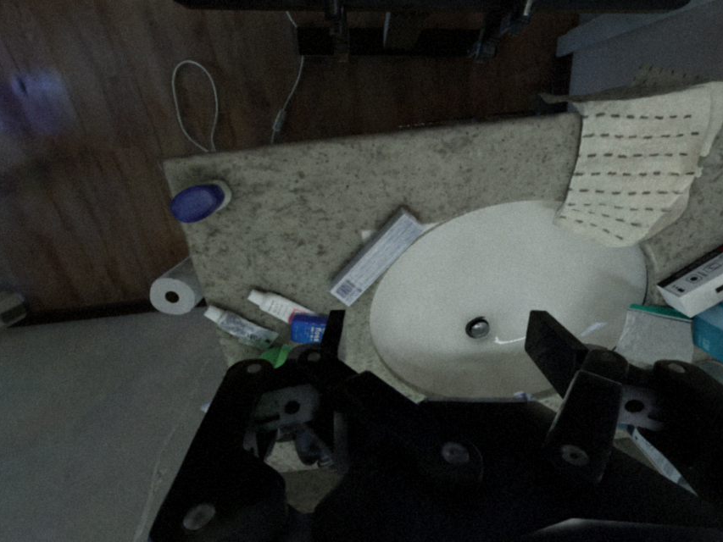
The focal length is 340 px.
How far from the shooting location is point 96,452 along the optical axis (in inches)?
29.82

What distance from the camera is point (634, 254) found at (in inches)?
19.25

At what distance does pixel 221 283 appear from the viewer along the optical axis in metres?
0.476

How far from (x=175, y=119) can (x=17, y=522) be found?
3.643ft

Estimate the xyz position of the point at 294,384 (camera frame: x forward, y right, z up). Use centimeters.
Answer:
(10.9, -2.1, -3.6)

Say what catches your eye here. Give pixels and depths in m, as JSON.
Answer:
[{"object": "cream patterned towel", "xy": [655, 113], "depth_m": 0.376}, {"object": "blue white container", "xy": [190, 201], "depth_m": 0.378}, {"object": "small grey tube", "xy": [261, 340], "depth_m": 0.504}]

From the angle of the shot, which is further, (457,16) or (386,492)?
(457,16)

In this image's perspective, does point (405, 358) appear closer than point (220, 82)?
Yes

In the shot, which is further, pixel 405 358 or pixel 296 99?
pixel 296 99

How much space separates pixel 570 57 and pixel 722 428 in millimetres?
1284

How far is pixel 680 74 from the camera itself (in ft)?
1.504

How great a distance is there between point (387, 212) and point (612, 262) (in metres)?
0.388

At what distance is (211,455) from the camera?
0.077 metres

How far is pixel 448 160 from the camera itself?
1.331ft

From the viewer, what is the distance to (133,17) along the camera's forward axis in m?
1.074

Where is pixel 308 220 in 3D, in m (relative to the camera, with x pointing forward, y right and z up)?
(0.439, -0.068, 0.065)

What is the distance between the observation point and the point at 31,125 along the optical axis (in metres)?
1.204

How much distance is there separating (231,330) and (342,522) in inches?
17.92
